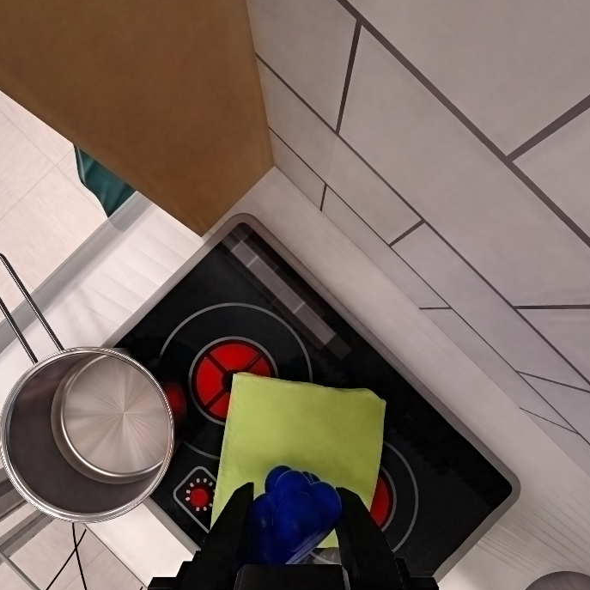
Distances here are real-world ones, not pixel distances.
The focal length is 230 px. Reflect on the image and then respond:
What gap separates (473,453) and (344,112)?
8.34 inches

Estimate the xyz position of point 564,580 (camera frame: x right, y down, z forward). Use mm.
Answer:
(182, 192, 143)

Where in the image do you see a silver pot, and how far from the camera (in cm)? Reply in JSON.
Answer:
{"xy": [82, 453], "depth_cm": 15.6}

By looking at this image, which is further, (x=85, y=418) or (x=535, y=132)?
(x=85, y=418)

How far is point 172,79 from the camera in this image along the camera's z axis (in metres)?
0.084

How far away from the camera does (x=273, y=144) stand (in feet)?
0.488

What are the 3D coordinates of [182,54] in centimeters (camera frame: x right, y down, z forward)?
(-3.6, -7.8, 8.1)

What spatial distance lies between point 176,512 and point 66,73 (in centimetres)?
22.4

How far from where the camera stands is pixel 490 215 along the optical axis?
0.069m

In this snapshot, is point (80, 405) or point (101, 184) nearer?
point (80, 405)

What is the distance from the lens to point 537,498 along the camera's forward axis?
0.152 metres

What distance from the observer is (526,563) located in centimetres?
14.9

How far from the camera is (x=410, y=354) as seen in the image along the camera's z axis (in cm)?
16.1

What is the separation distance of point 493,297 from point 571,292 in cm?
2.8

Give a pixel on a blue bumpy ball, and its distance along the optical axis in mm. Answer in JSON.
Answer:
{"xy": [290, 529], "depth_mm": 86}

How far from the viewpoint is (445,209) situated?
0.081 m

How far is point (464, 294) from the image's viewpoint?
0.109 metres

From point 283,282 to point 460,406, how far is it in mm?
151

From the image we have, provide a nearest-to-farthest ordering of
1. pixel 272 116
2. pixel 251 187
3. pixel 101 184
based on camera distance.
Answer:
pixel 272 116 → pixel 251 187 → pixel 101 184
